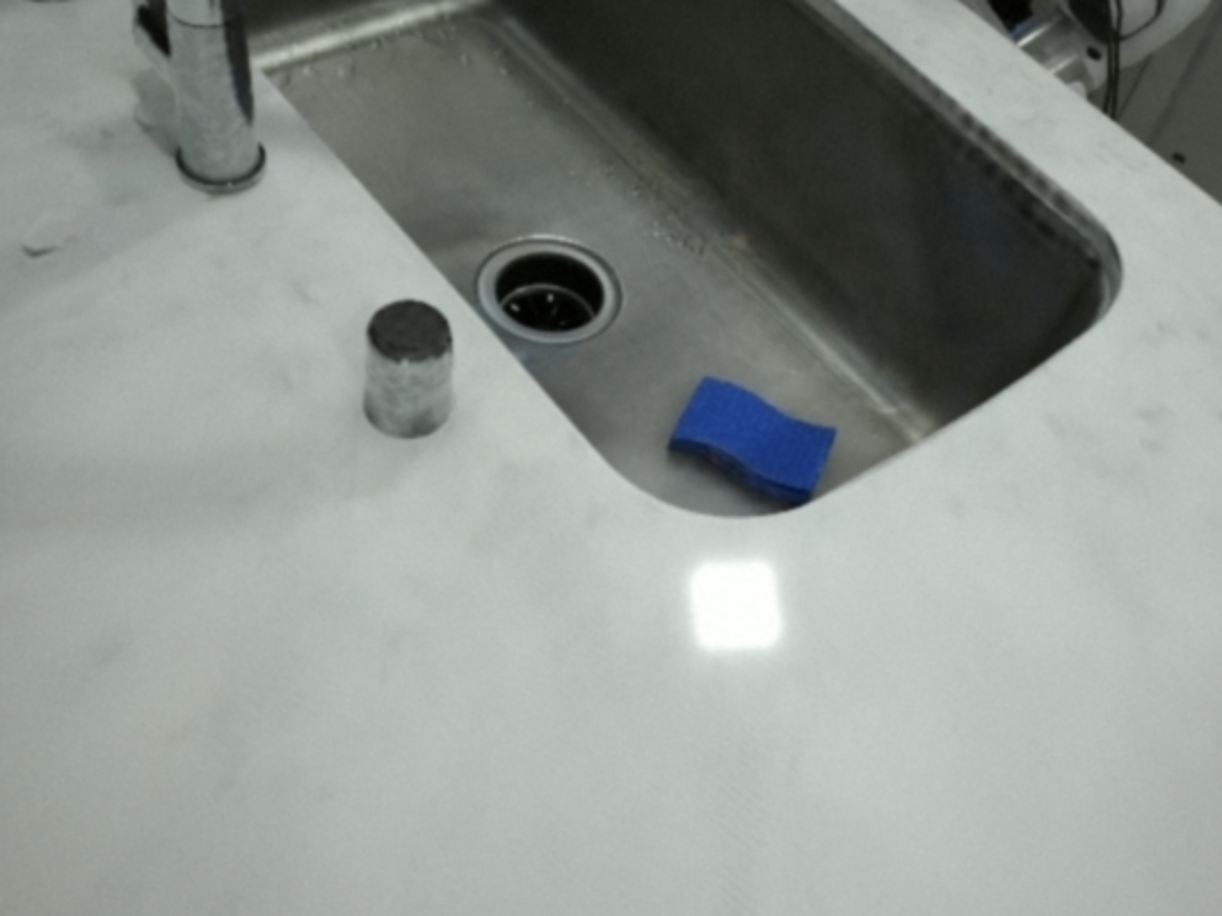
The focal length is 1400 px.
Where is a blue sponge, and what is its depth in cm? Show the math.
Pixel: (757, 460)
Edge pixels: (685, 410), (822, 470)
Apparent size = √((822 − 685)² + (470 − 410)²) = 150 px
Real size ≈ 11.2 cm
Depth = focal length × real size / apparent size = 1400 × 11.2 / 150 = 104.5 cm
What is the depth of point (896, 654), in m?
0.70
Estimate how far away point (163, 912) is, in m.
0.55
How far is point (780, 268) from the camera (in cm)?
118.5
